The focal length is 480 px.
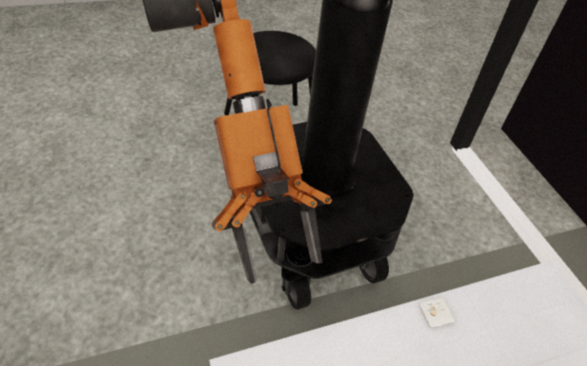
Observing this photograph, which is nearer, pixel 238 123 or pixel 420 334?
pixel 238 123

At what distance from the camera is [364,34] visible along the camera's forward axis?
1.050 metres

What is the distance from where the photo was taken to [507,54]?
5.939 ft

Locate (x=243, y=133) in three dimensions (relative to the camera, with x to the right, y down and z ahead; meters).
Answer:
(-0.055, -0.055, 0.532)

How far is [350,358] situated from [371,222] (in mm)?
538

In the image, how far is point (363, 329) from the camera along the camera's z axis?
94.0cm

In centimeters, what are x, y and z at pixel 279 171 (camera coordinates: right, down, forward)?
(-1.5, -1.3, 52.8)

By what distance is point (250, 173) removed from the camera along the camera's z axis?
53.4 cm

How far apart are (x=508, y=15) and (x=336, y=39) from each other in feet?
3.263

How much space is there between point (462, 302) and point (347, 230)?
42.6cm

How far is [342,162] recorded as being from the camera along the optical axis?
1.348 m

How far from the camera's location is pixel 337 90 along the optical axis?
1.164 metres

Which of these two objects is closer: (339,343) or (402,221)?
(339,343)

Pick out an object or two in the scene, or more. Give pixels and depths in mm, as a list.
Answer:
- white square block (437, 307): 977 mm

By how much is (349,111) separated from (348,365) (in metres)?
0.614

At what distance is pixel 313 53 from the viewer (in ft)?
6.248

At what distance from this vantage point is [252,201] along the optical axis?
0.539 metres

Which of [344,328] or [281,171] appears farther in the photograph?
[344,328]
